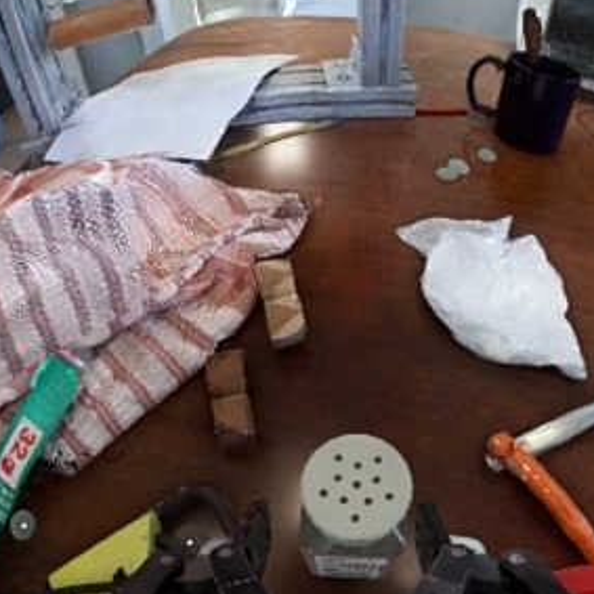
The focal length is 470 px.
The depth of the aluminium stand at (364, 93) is 19.0 in.
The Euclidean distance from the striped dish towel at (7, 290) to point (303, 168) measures 11.2 in.
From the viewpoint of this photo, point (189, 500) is 9.5 in away.
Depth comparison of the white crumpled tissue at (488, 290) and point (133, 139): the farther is point (133, 139).
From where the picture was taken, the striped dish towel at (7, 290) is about 10.9 in away.
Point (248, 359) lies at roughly 12.2 in from the camera.
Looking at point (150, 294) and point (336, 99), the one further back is point (336, 99).
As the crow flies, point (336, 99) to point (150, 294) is 12.0 in.
